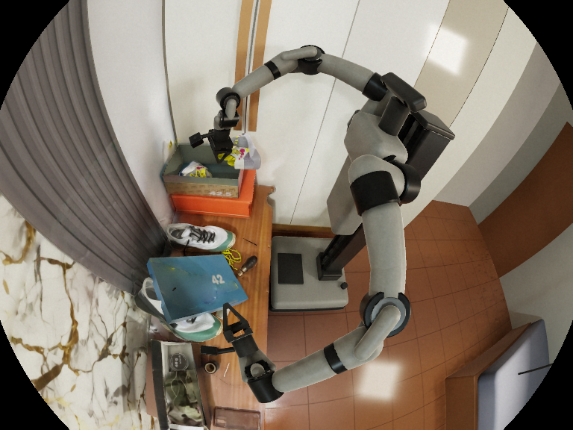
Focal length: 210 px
farther item, the blue lid at [204, 290] vs the open shoe box at [158, 349] - The blue lid.
camera-to-brown phone case at [245, 417] distance - 480mm.
the orange shoe box at [243, 207] depth estimate - 924mm.
point [362, 328] distance from lens - 326mm.
